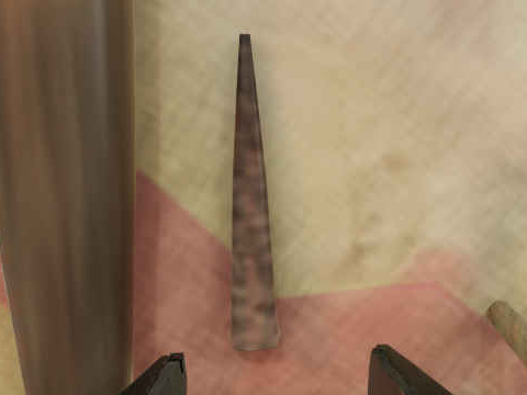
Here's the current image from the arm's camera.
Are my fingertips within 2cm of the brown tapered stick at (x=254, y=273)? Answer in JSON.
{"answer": false}

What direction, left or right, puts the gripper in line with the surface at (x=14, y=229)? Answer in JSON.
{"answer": "left"}

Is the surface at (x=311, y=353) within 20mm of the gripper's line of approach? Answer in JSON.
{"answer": false}

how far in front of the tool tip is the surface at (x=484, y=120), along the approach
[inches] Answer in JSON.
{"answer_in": 2.4}

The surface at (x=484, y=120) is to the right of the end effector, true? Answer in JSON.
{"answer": true}

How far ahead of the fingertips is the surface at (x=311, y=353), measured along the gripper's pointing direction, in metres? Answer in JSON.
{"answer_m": 0.042}

